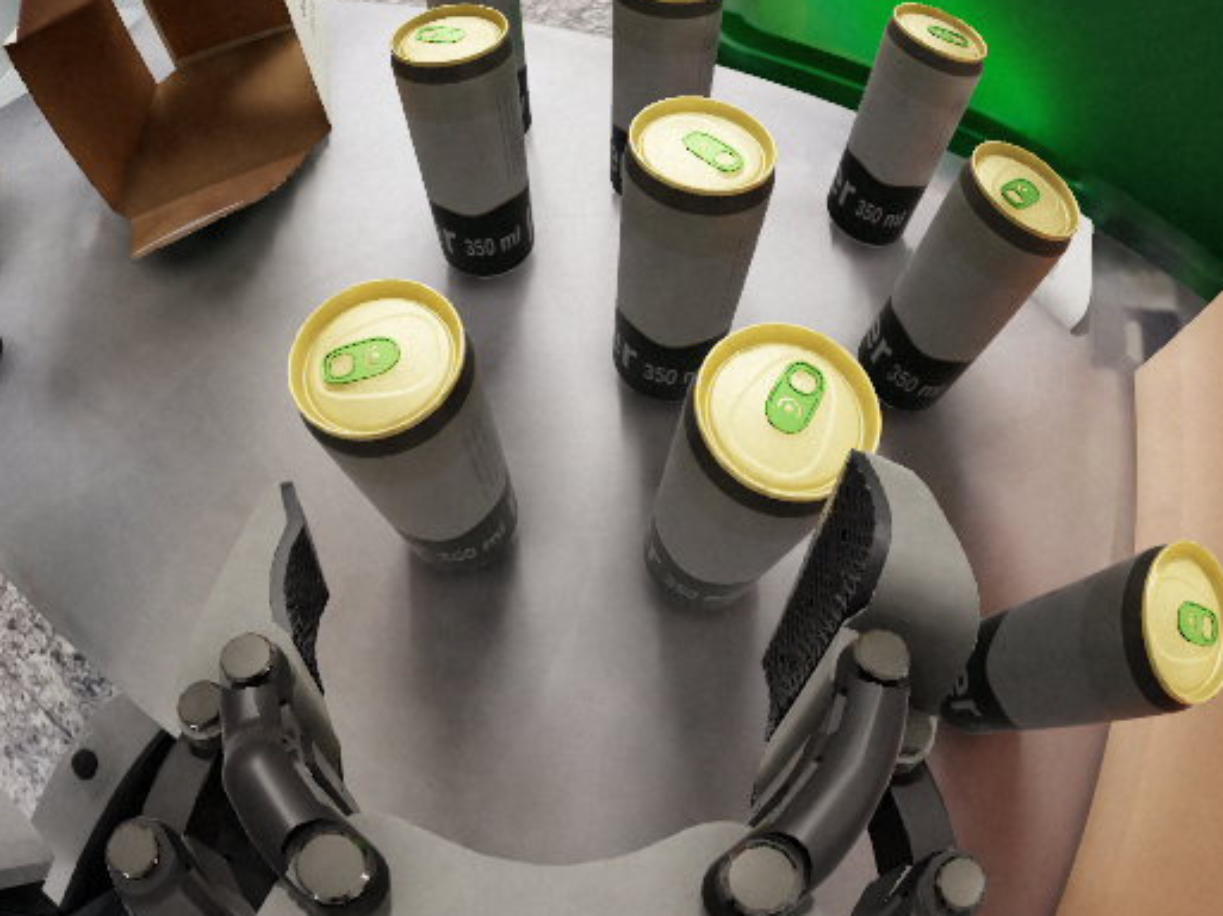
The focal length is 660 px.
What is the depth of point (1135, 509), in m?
0.291
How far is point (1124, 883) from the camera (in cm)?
17.3
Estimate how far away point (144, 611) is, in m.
0.316
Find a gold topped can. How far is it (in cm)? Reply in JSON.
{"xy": [392, 435], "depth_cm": 17.8}
